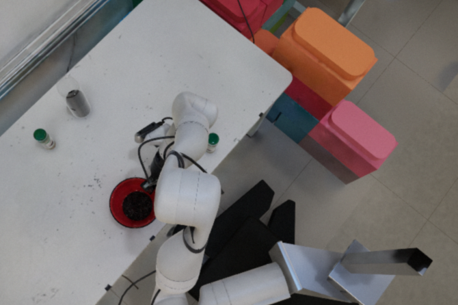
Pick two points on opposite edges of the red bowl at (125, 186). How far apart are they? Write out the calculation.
True size: about 15.4 cm
Edge pixels: (132, 177), (133, 228)
Size in the image = sqrt((133 - 132)^2 + (228 - 177)^2) = 51 px
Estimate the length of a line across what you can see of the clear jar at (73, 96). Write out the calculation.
True size: about 6.5 cm
Edge pixels: (64, 102), (82, 91)
Size in the image = sqrt((82 - 64)^2 + (102 - 91)^2) = 21 px
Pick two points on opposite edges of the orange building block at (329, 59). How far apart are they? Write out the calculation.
True size: about 30.6 cm
Edge pixels: (288, 27), (358, 82)
Size in the image = sqrt((358 - 288)^2 + (82 - 27)^2) = 89 px
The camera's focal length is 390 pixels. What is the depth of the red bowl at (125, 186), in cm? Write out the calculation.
Distance = focal length * true size / size in the image = 390 * 15.4 / 51 = 117.8 cm
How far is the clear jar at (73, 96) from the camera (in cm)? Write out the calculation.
Distance = focal length * true size / size in the image = 390 * 6.5 / 21 = 120.7 cm
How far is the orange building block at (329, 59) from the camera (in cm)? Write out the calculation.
Distance = focal length * true size / size in the image = 390 * 30.6 / 89 = 134.1 cm
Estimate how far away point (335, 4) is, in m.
2.057
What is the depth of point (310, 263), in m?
0.901
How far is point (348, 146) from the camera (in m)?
1.573
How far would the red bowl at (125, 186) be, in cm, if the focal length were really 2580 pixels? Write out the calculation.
Distance = focal length * true size / size in the image = 2580 * 15.4 / 51 = 779.1 cm
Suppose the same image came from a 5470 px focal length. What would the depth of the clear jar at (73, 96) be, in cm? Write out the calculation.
Distance = focal length * true size / size in the image = 5470 * 6.5 / 21 = 1693.1 cm
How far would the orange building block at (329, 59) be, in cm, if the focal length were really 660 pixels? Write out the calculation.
Distance = focal length * true size / size in the image = 660 * 30.6 / 89 = 226.9 cm
